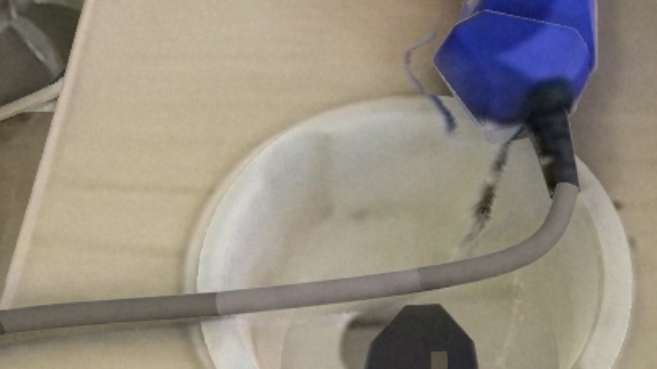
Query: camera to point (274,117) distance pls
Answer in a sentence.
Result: Point (274,117) is at a depth of 8.2 inches.
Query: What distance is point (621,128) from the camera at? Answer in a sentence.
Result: Measured from the camera, point (621,128) is 7.8 inches away.
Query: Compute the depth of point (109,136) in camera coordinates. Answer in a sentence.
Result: The range from the camera to point (109,136) is 8.3 inches.
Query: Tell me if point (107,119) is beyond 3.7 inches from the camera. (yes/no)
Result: yes
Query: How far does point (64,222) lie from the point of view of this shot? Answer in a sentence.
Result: From the viewpoint of this photo, point (64,222) is 7.8 inches away.
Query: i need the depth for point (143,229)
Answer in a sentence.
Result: In this image, the depth of point (143,229) is roughly 7.7 inches.
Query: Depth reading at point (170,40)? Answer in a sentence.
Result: In this image, the depth of point (170,40) is roughly 8.8 inches.
